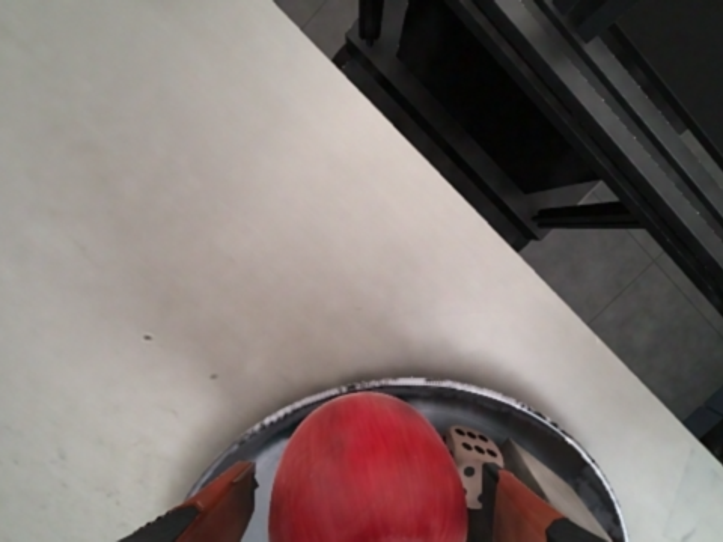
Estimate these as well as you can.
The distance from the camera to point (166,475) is 176 millimeters.
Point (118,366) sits 167 millimeters from the camera.
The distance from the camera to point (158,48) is 146 millimeters.
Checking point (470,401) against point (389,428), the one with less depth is point (389,428).
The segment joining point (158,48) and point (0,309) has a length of 152 millimeters.
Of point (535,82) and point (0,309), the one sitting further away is point (535,82).
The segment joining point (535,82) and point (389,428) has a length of 215 millimeters.
